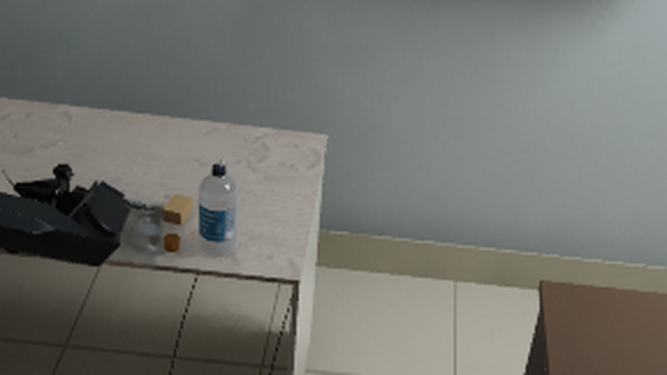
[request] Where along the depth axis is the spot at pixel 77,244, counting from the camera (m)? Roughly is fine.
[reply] 2.0 metres
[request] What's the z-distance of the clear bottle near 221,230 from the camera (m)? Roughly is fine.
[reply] 2.4 metres
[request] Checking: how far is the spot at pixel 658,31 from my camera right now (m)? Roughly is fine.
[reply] 3.0 metres
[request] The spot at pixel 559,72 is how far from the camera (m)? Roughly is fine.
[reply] 3.1 metres
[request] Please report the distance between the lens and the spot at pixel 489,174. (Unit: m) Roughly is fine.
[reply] 3.3 metres
